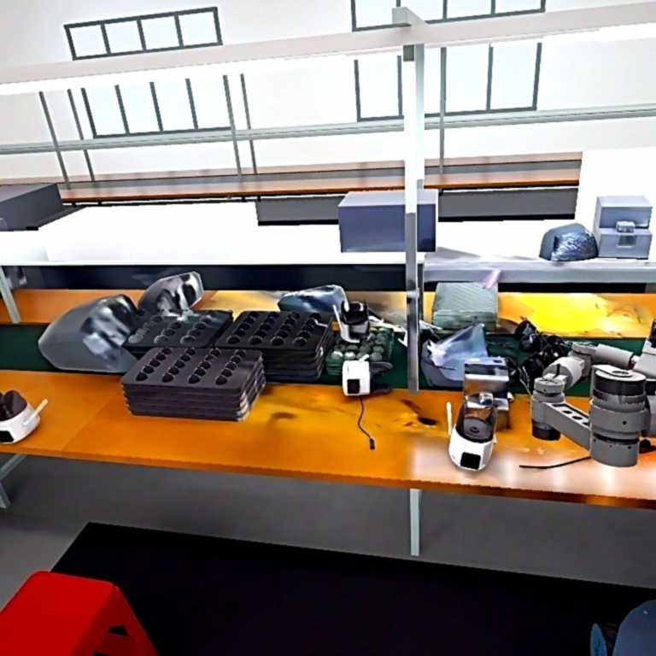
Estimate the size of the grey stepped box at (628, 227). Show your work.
True size ≈ 15.1 cm
Opposite edges: (592, 227), (648, 227)
Size in the image = 648 - 592 = 56 px
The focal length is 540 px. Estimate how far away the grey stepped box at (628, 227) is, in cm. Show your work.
Depth = focal length * true size / size in the image = 540 * 15.1 / 56 = 145.6 cm
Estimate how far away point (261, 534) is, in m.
2.243
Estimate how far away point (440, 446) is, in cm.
151.1
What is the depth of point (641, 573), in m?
1.937
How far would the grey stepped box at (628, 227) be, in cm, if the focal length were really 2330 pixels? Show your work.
Depth = focal length * true size / size in the image = 2330 * 15.1 / 56 = 628.3 cm
